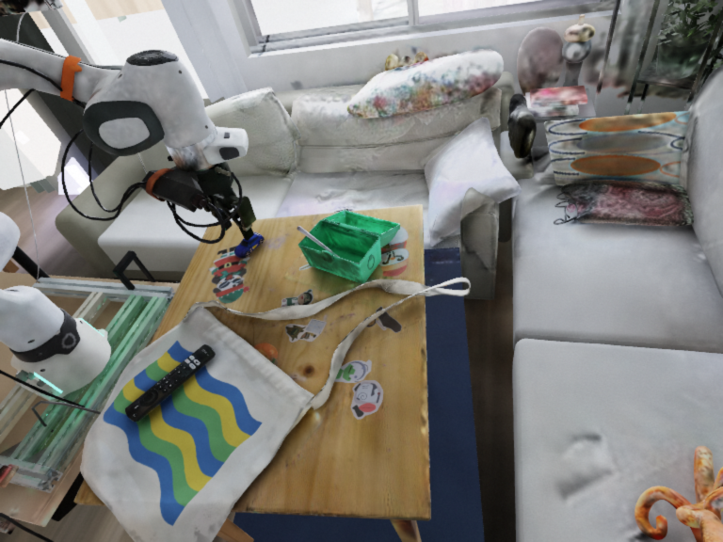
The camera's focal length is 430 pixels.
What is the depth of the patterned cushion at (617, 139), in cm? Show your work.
True span ≈ 23.5 cm
Opposite edges: (616, 115), (620, 180)
Span in pixels = √((620 - 616)² + (180 - 115)²) = 65 px
Distance from the camera = focal length × true span / span in pixels = 430 × 23.5 / 65 = 155.5 cm
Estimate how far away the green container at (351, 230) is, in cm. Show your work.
True span ≈ 14.6 cm
Opposite edges: (311, 229), (381, 253)
Span in pixels = √((381 - 311)² + (253 - 229)²) = 74 px
Distance from the camera = focal length × true span / span in pixels = 430 × 14.6 / 74 = 84.8 cm
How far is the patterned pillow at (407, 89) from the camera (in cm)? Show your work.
True span ≈ 67.1 cm
Opposite edges: (349, 102), (503, 68)
Span in pixels = √((503 - 349)² + (102 - 68)²) = 158 px
Distance from the camera = focal length × true span / span in pixels = 430 × 67.1 / 158 = 182.6 cm
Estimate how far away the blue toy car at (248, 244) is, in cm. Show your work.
True span ≈ 6.8 cm
Opposite edges: (236, 256), (260, 234)
Span in pixels = √((260 - 236)² + (256 - 234)²) = 33 px
Distance from the camera = focal length × true span / span in pixels = 430 × 6.8 / 33 = 88.6 cm
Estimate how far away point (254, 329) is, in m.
0.76
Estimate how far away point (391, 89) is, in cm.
190.0
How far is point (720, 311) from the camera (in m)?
1.19
